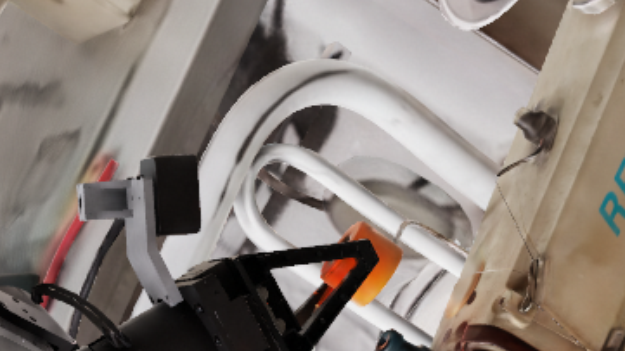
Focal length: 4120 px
(1) Which is the far one, the red strip located at (52,268) or the white metal chair located at (231,161)?
Solution: red strip
(2) Quick check: how far is the red strip located at (52,268) from the white metal chair located at (231,161) (meters)? Digits only.
Solution: 0.53
(3) Which object lies further away from the lens, the spot at (577,83) or the spot at (340,90)?
Solution: spot at (340,90)
